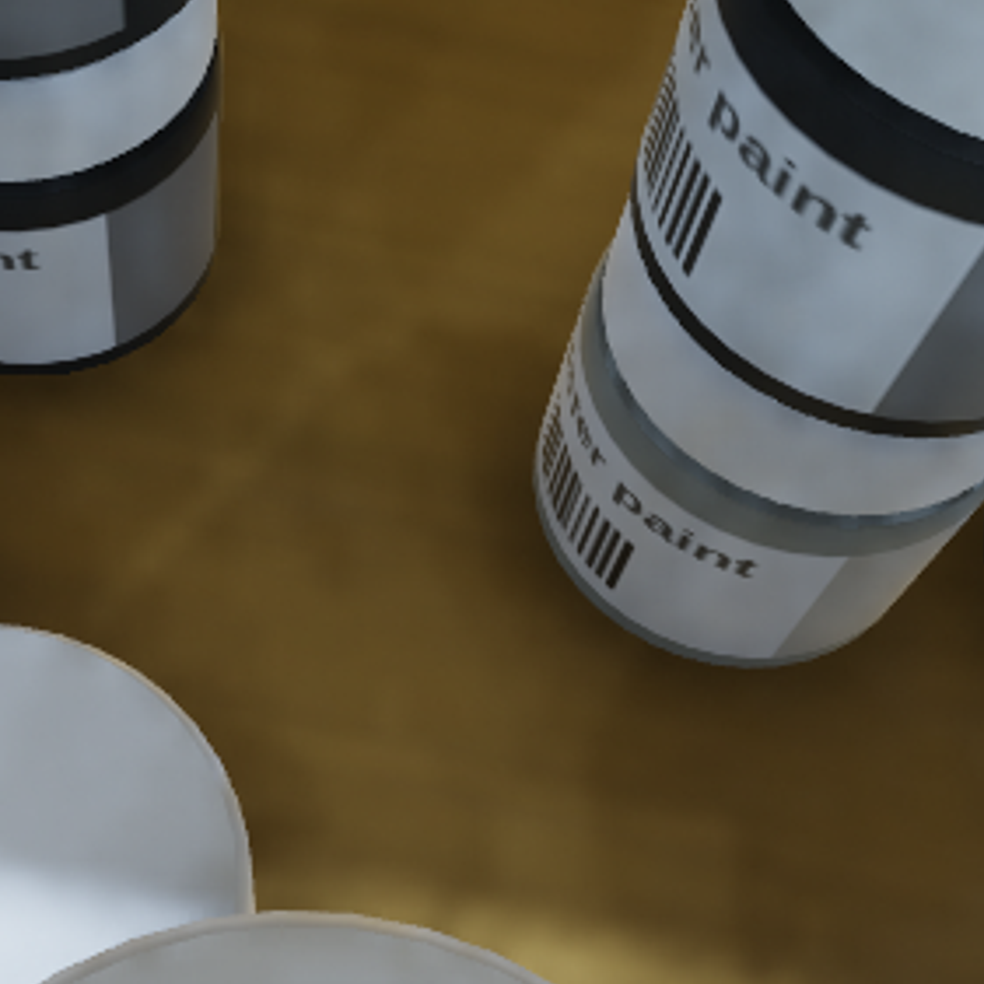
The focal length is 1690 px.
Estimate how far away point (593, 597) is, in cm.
20.1
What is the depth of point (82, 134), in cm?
17.6
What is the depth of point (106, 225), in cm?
18.9
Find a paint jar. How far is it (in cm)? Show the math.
Position in the image: (730, 551)
Endpoints: (550, 403), (910, 581)
Apparent span = √((910 − 550)² + (581 − 403)²) = 402 px
True span ≈ 4.4 cm
Distance from the camera = focal length × true span ÷ apparent span = 1690 × 4.4 ÷ 402 = 18.5 cm
